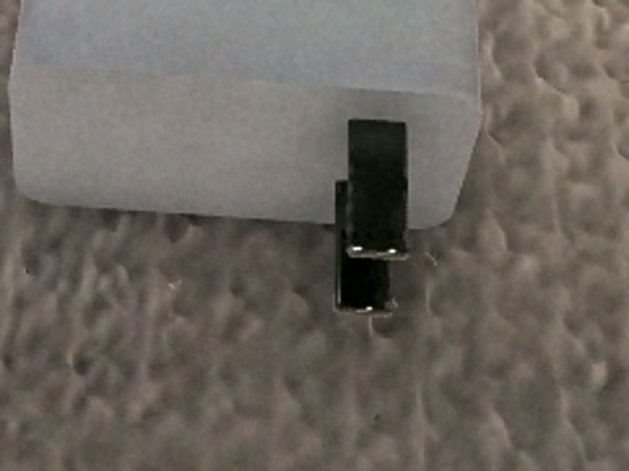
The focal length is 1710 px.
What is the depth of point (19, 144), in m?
0.184
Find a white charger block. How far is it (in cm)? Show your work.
Position in the image: (263, 71)
Edge pixels: (21, 5), (478, 45)
Span in pixels = √((478 - 21)² + (45 - 5)²) = 459 px
True span ≈ 4.8 cm
Distance from the camera = focal length · true span / span in pixels = 1710 · 4.8 / 459 = 17.9 cm
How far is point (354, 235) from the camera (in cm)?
17.0
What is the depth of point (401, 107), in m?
0.177
